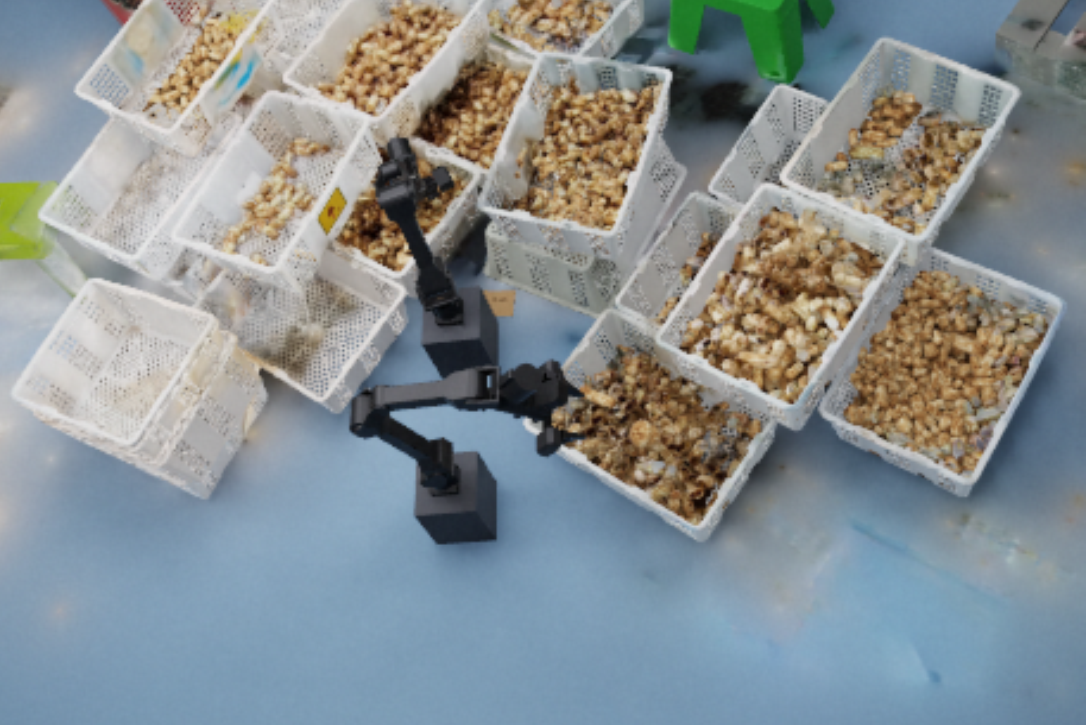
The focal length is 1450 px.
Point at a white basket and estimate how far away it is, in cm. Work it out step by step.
Pixel: (222, 179)
Edge pixels: (232, 270), (333, 104)
Span in the image = sqrt((333 - 232)^2 + (270 - 104)^2) = 194 px
Physical span: about 48.5 cm
Depth = focal length * physical span / span in the image = 1450 * 48.5 / 194 = 362.5 cm
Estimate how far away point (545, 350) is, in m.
3.53
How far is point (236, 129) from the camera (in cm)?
373.4
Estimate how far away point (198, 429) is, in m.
3.34
